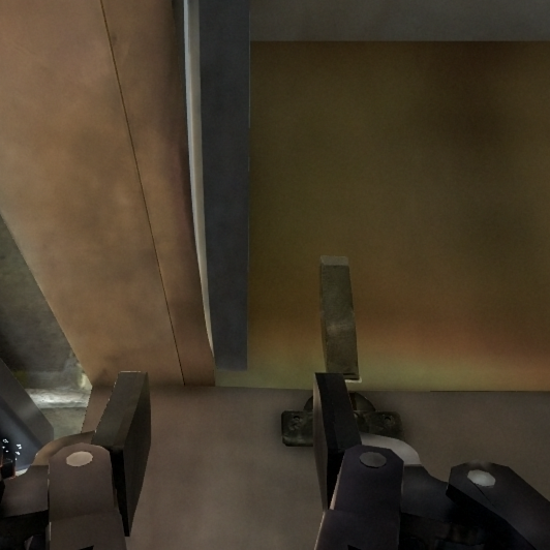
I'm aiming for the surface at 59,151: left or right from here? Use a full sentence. To reach the surface at 59,151, the hand has to go left.
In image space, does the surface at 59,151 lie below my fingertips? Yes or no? No.
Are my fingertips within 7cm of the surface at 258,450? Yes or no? No
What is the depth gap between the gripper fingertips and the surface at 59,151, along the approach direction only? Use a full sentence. For the fingertips to be even with the surface at 59,151, the arm must advance 4.4cm.
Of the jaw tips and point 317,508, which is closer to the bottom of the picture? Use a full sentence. Point 317,508 is closer to the bottom edge than the jaw tips.
